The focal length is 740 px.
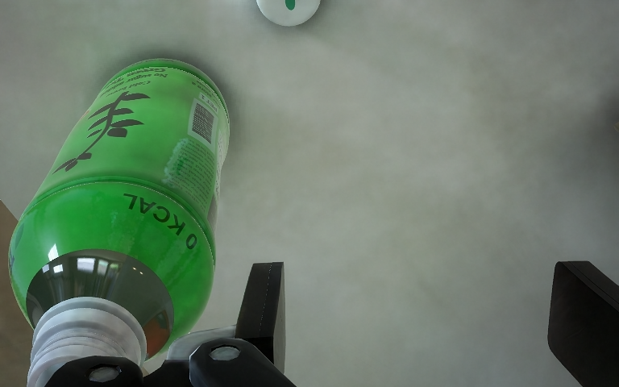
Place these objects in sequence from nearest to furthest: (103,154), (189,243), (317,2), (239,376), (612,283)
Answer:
1. (239,376)
2. (612,283)
3. (189,243)
4. (103,154)
5. (317,2)

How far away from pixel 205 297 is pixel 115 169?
51mm

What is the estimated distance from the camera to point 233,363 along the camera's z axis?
11.6 centimetres

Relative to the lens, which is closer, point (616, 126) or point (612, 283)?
point (612, 283)

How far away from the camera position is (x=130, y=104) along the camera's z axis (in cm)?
30.2

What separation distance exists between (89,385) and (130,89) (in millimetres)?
226

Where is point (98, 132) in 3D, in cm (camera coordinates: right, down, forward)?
(-8.0, -2.3, 28.0)

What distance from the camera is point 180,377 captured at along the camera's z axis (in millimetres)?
122

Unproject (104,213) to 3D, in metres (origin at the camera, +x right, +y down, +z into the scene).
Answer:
(-0.062, 0.006, 0.224)

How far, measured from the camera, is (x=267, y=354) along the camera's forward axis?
0.128 m

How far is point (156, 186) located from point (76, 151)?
0.156 feet

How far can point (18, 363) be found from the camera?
716 millimetres

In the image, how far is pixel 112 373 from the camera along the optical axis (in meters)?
0.114

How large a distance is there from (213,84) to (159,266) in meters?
0.156

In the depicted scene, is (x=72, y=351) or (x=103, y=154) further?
(x=103, y=154)

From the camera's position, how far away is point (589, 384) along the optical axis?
0.150 metres

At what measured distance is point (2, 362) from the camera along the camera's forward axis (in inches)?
28.24
